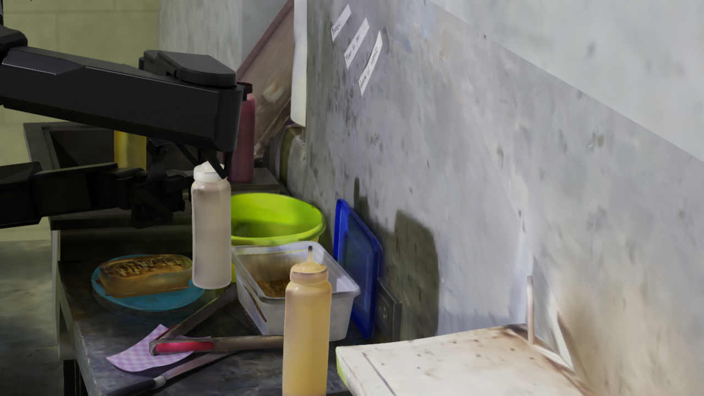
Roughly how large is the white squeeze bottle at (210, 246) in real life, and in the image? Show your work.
True span ≈ 18.1 cm
Endpoints: (210, 182), (211, 289)
Span in pixels = √((211 − 210)² + (289 − 182)²) = 107 px
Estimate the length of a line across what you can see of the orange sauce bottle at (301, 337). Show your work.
True span ≈ 6.8 cm
Endpoints: (283, 337), (328, 338)
Span in pixels = √((328 − 283)² + (338 − 337)²) = 45 px
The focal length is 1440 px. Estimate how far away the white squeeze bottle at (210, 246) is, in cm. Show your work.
Distance = focal length × true span / span in pixels = 1440 × 18.1 / 107 = 243.6 cm
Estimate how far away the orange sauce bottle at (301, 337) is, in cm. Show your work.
Distance = focal length × true span / span in pixels = 1440 × 6.8 / 45 = 217.6 cm
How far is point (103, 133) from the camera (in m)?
3.408
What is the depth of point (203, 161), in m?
2.361
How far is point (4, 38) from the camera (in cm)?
201.0
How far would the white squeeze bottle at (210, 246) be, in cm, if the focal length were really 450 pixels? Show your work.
Distance = focal length × true span / span in pixels = 450 × 18.1 / 107 = 76.1 cm
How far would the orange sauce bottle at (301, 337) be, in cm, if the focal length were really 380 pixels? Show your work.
Distance = focal length × true span / span in pixels = 380 × 6.8 / 45 = 57.4 cm
